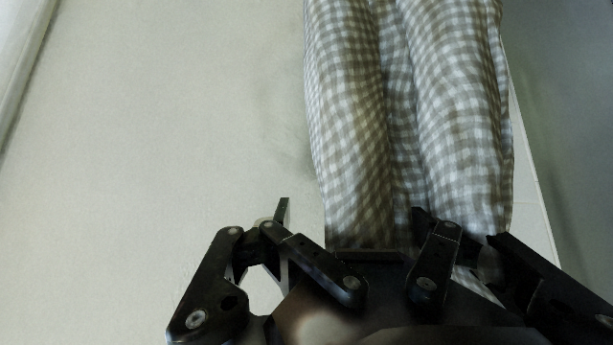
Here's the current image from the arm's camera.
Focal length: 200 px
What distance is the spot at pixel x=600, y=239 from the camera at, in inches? about 15.0 inches
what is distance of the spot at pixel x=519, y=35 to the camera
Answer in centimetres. about 47.5 centimetres
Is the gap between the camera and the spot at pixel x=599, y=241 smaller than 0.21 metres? no
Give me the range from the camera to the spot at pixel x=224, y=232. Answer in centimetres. about 10.4 centimetres
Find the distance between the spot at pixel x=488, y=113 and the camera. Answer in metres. about 0.118 metres
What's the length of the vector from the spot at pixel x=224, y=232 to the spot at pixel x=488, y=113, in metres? about 0.167 metres
